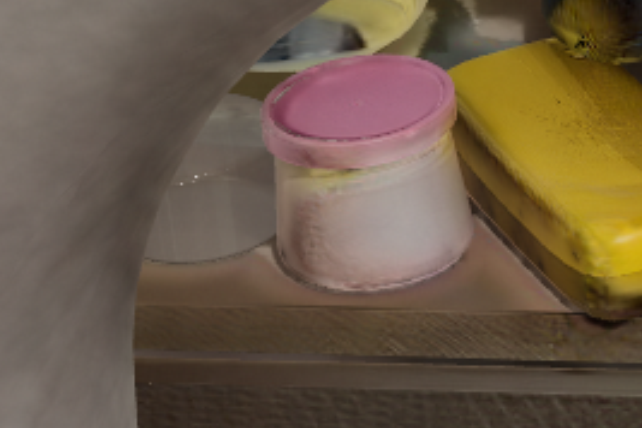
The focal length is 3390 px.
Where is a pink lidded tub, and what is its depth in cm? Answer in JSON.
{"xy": [371, 220], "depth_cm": 115.6}
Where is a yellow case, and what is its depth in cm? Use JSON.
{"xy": [537, 167], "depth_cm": 117.0}
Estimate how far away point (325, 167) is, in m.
1.146
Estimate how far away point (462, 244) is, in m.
1.181
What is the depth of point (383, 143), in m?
1.142
